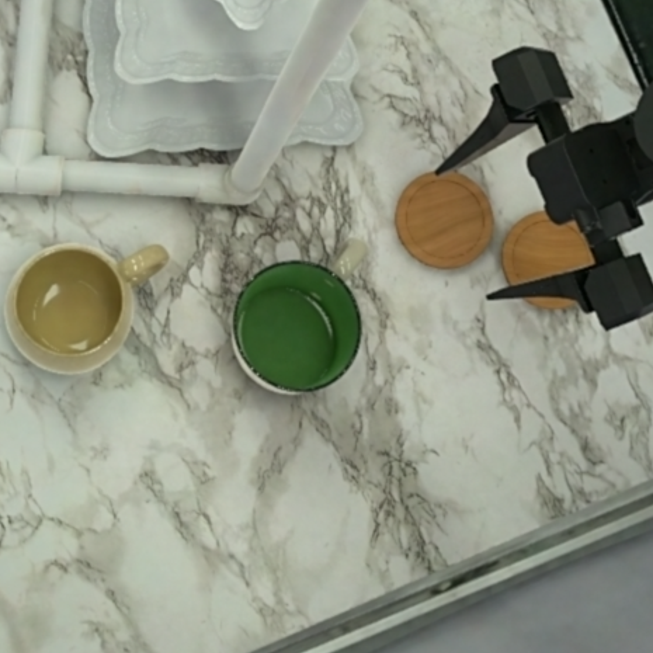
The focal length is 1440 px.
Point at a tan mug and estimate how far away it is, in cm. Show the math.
Pixel: (45, 309)
Edge pixels: (25, 263), (131, 323)
Size in pixels = √((131 − 25)² + (323 − 263)²) = 122 px
Real size ≈ 9.6 cm
Depth = focal length × real size ÷ size in pixels = 1440 × 9.6 ÷ 122 = 113.3 cm
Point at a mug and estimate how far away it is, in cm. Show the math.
Pixel: (309, 325)
Edge pixels: (292, 394), (301, 260)
Size in pixels = √((301 − 292)² + (394 − 260)²) = 134 px
Real size ≈ 10.5 cm
Depth = focal length × real size ÷ size in pixels = 1440 × 10.5 ÷ 134 = 112.8 cm
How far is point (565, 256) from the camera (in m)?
1.26
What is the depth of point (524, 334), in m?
1.25
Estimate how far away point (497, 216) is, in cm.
126.9
